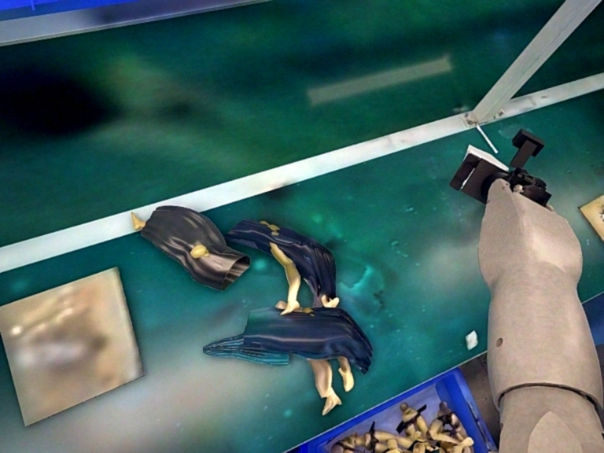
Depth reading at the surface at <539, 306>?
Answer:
48.0cm
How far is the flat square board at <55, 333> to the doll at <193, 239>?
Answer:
23.6cm
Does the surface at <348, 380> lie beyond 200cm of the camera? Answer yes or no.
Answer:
No
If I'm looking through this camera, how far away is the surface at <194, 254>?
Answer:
69.0cm
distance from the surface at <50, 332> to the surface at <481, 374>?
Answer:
111.3cm
